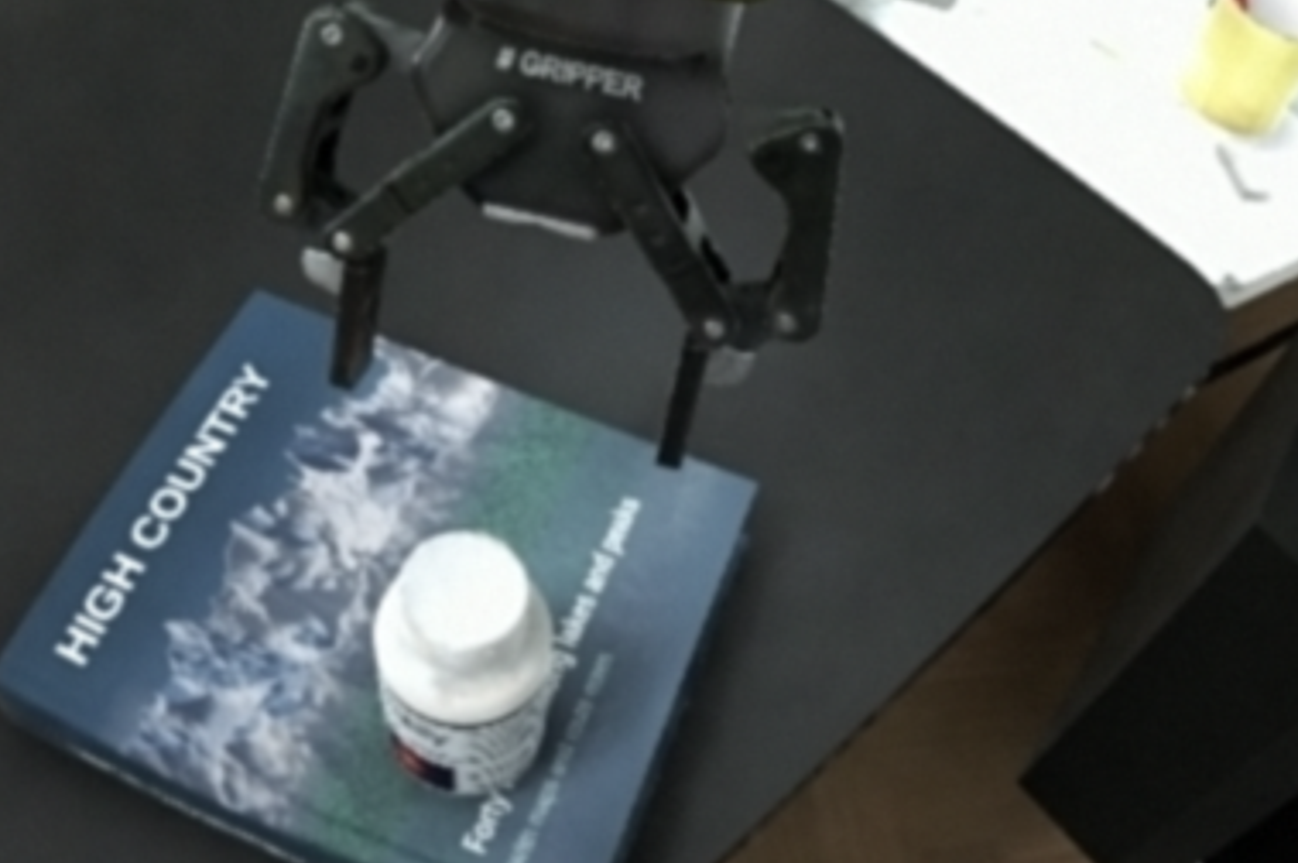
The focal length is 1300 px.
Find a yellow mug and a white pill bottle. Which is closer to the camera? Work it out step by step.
Yellow mug: at (1227, 63), depth ≈ 84.7 cm
White pill bottle: at (457, 751), depth ≈ 38.8 cm
Compare the depths: 38.8 < 84.7
Closer to the camera: white pill bottle
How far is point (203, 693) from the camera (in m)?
0.42
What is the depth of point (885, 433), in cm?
61.9
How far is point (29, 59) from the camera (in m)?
0.65
